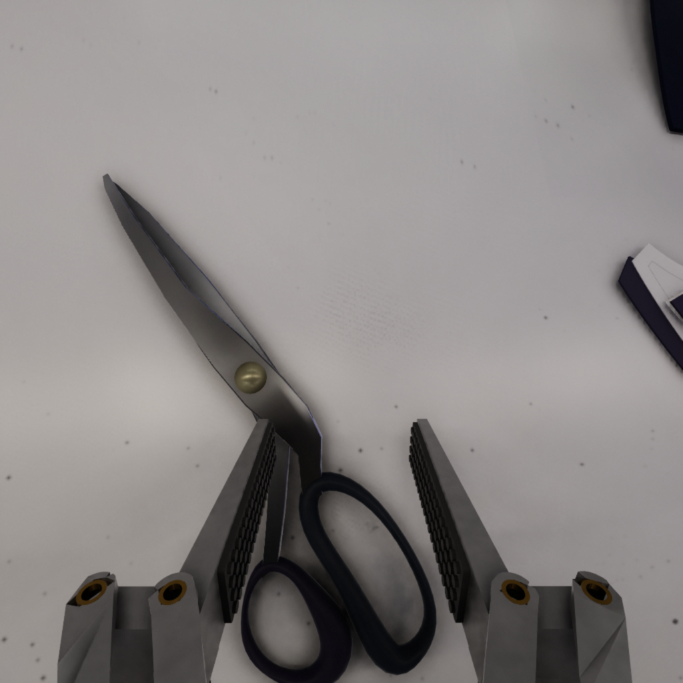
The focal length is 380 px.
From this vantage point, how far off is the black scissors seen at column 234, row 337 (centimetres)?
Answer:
19 centimetres.
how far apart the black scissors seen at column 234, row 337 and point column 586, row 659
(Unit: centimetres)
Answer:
Approximately 17 centimetres.
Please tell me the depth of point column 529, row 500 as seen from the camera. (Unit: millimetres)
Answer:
That's 206 millimetres.
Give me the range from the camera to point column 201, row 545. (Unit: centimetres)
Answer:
Around 10 centimetres.
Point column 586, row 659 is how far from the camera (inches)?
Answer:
It's 3 inches away.
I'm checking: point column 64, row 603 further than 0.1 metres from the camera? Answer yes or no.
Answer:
Yes
